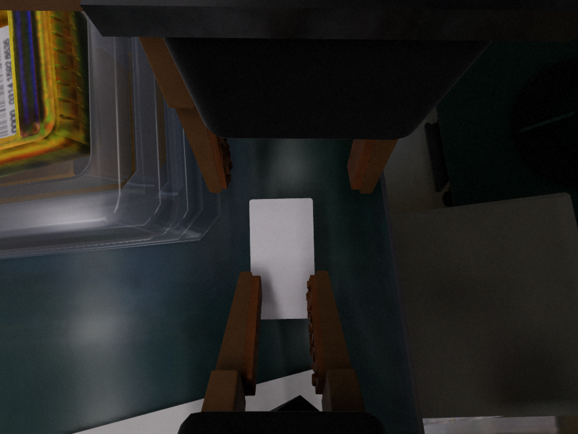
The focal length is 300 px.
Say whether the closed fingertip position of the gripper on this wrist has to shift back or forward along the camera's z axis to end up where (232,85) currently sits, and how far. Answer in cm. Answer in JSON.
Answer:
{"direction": "back", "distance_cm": 8.6}

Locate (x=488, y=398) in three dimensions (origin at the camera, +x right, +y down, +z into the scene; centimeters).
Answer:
(20.1, 18.2, 30.7)

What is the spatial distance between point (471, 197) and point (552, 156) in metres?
0.158

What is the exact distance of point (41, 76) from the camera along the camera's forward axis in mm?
101

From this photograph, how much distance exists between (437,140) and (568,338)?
19.73 inches

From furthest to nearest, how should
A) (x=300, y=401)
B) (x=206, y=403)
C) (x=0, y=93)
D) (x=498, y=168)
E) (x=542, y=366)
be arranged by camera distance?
(x=498, y=168) → (x=542, y=366) → (x=0, y=93) → (x=206, y=403) → (x=300, y=401)

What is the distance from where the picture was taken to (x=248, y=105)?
26 mm

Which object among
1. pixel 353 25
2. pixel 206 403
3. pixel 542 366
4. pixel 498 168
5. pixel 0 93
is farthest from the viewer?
pixel 498 168

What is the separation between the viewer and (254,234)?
0.113 m

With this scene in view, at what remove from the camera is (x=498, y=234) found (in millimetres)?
318

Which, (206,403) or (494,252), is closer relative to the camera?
(206,403)

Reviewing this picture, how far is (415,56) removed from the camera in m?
0.021

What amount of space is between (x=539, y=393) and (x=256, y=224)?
363 mm

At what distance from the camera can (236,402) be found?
0.232 feet

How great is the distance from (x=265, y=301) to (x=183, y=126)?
67 mm

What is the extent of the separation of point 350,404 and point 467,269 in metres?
0.304

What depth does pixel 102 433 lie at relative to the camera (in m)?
0.151

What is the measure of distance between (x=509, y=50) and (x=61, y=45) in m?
0.775

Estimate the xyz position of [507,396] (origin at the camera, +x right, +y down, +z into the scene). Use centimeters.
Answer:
(21.9, 17.9, 30.4)

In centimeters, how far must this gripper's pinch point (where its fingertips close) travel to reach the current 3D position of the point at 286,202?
3.1

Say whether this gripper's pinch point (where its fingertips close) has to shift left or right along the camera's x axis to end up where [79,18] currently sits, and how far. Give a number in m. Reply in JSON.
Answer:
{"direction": "left", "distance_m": 0.079}

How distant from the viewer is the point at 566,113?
1.756 ft

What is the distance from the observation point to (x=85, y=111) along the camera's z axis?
110 millimetres

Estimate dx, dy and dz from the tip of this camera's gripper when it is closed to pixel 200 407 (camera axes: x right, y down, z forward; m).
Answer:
(-0.041, 0.067, 0.035)

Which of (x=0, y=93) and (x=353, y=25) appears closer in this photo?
(x=353, y=25)

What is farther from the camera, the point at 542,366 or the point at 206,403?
the point at 542,366

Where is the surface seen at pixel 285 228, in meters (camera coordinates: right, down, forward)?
(-0.002, 0.004, 0.113)
